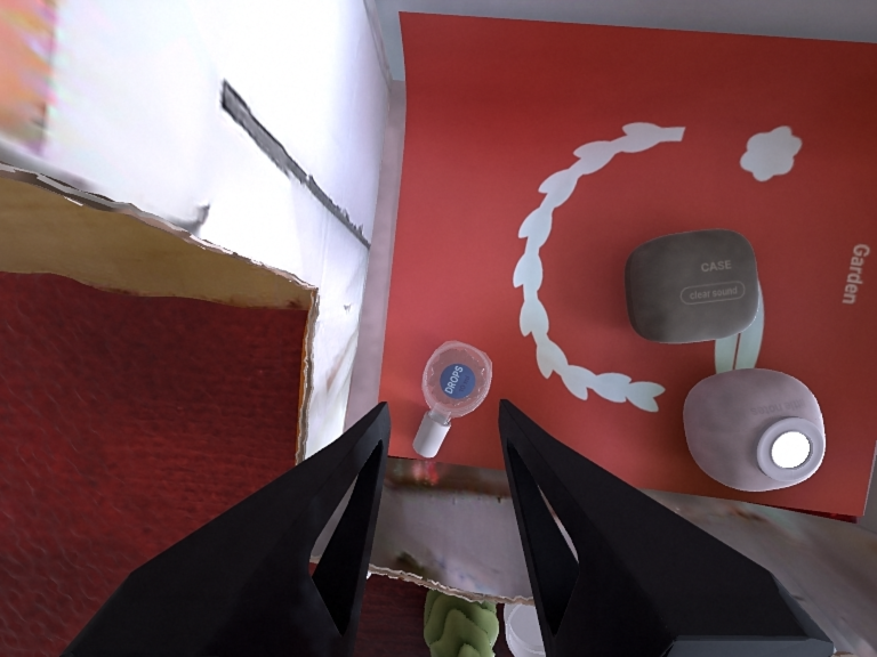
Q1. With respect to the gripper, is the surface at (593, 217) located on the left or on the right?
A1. I'm going with right.

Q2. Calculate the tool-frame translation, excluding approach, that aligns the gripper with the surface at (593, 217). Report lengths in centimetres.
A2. The in-plane displacement from the gripper axis to the surface at (593, 217) amounts to 7.7 centimetres right and 7.4 centimetres up.

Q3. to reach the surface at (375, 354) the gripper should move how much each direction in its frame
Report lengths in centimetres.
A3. 3.8 centimetres left, 0.6 centimetres up and 3.7 centimetres forward, relative to the hand.

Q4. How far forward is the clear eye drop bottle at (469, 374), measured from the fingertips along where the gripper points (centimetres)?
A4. Looks like 1.7 centimetres.

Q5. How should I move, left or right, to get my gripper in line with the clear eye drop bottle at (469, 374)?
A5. For the clear eye drop bottle at (469, 374), it's right.

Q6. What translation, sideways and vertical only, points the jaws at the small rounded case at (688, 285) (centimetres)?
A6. Adjust 10.3 centimetres right and 4.9 centimetres up.

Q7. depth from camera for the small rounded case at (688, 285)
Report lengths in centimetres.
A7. It's roughly 10.9 centimetres from the lens.

